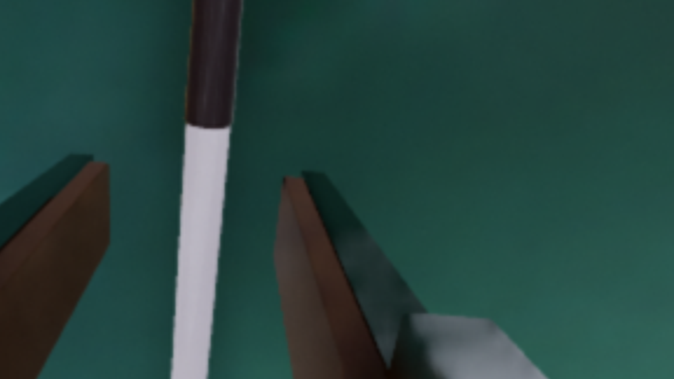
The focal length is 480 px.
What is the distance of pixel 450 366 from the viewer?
30 millimetres

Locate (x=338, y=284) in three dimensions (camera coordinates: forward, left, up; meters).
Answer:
(0.048, 0.001, -0.009)

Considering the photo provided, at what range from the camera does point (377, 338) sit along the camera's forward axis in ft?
0.130

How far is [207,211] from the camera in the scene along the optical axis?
0.286 ft

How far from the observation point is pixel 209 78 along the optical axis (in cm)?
7.9

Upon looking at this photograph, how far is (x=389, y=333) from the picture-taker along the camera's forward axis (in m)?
0.041

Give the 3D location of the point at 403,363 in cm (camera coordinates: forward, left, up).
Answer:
(3.4, -0.3, -1.2)

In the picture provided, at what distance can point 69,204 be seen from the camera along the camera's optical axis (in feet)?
0.173

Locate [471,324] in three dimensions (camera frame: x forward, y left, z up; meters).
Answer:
(0.035, -0.008, -0.009)

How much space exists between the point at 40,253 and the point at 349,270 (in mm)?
32

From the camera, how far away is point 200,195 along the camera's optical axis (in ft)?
0.281

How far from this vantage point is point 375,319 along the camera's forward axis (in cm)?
4.2

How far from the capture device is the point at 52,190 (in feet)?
0.179
